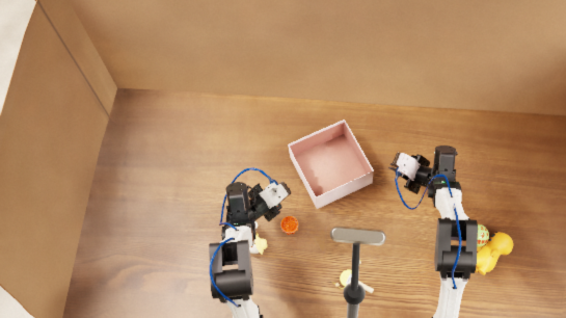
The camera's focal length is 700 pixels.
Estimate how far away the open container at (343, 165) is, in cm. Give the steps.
Actual size ≈ 20.9 cm
Edges: (315, 132), (346, 194)
Size in pixels = √((346 - 315)² + (194 - 132)²) = 69 px
Distance from the camera = focal length · actual size / size in pixels = 700 · 20.9 / 69 = 212.0 cm
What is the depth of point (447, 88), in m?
2.137
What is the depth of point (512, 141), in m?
2.189
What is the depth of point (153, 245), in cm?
204.8
